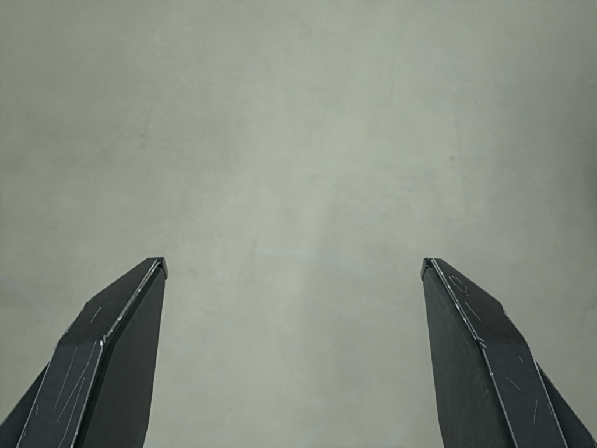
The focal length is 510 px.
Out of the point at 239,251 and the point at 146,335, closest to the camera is the point at 146,335.
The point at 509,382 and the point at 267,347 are 13 centimetres apart.
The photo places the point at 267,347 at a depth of 19 centimetres.
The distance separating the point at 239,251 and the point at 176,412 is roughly 6 centimetres.
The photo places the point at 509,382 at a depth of 7 centimetres.
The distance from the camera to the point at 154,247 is 20 centimetres.
